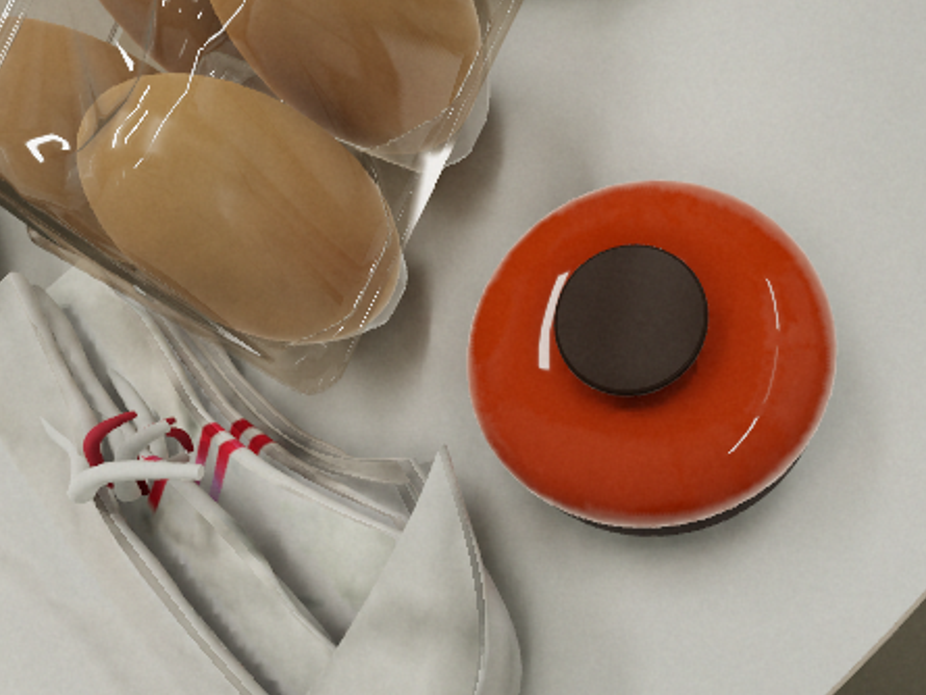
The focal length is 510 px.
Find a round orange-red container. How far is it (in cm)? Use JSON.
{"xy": [623, 377], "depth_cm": 7.4}
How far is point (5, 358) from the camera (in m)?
0.133
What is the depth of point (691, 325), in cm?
7.2
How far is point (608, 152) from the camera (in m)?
0.125
